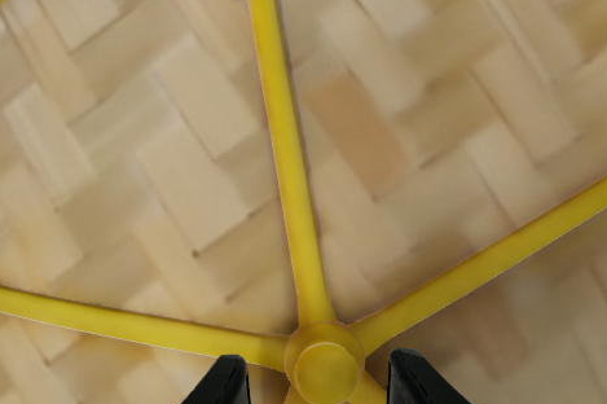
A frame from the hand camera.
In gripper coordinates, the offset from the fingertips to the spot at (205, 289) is 25 mm to the left, 15 mm up and 18 mm forward.
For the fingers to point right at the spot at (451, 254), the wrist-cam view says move up.
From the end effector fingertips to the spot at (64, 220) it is 73 mm.
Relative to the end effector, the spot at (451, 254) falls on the right.
